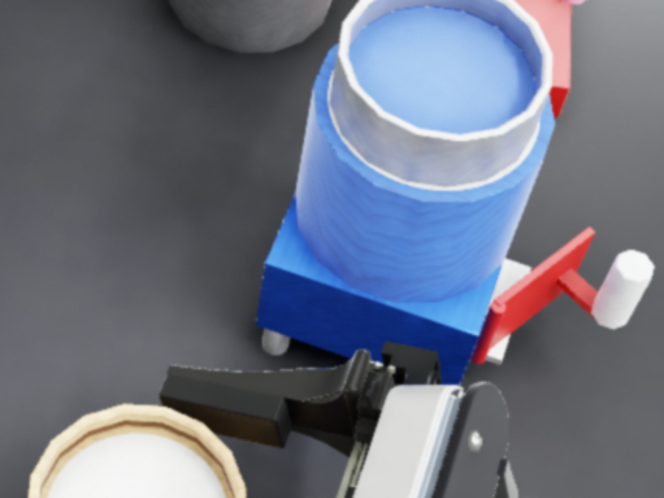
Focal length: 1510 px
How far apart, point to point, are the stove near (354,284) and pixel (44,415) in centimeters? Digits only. 14
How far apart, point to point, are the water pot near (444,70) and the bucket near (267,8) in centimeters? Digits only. 18
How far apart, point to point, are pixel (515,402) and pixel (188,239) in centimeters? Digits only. 15
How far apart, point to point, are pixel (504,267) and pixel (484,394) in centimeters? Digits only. 21
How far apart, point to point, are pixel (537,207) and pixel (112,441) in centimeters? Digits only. 25
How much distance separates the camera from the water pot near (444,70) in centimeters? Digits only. 53
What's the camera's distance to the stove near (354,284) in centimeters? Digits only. 56
